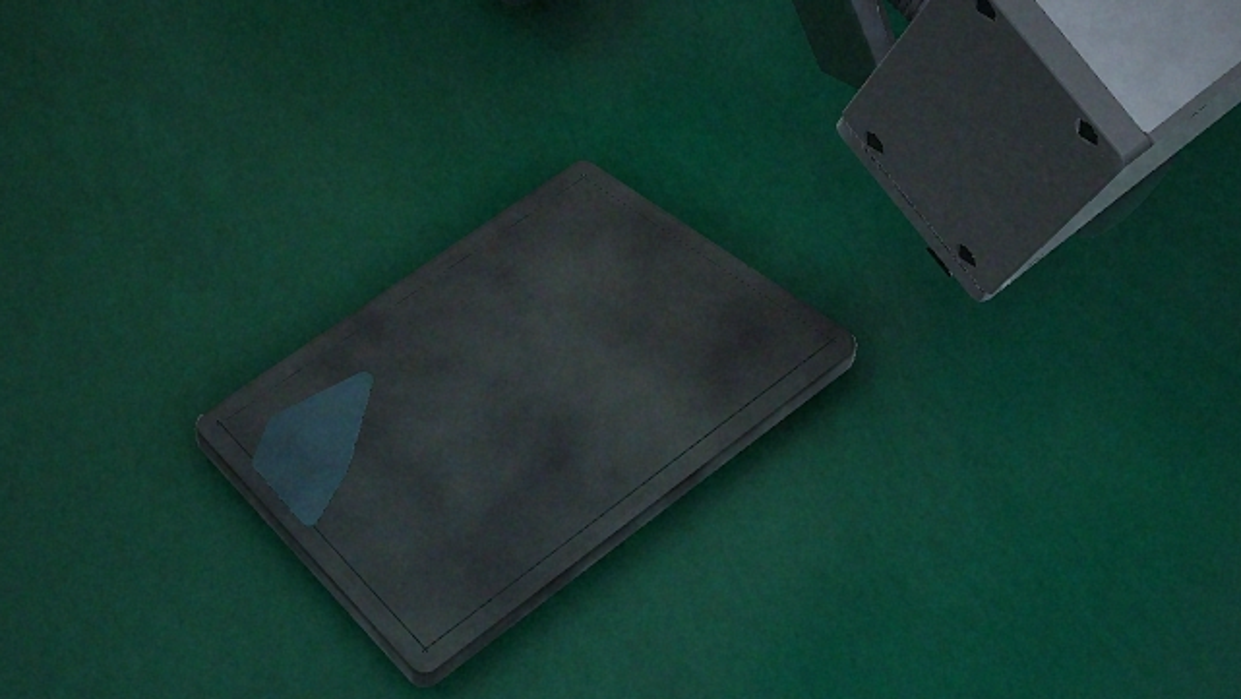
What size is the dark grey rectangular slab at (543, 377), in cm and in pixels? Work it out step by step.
Actual size ≈ 11.8 cm
Opposite edges: (303, 561), (715, 246)
Size in pixels = √((715 − 303)² + (561 − 246)²) = 519 px
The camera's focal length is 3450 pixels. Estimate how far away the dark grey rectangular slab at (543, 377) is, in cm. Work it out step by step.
Distance = focal length × actual size ÷ size in pixels = 3450 × 11.8 ÷ 519 = 78.4 cm
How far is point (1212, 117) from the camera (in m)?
0.636
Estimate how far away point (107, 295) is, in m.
0.772
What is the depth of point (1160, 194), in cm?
80.4
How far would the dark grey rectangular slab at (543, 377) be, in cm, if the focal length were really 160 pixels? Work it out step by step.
Distance = focal length × actual size ÷ size in pixels = 160 × 11.8 ÷ 519 = 3.6 cm
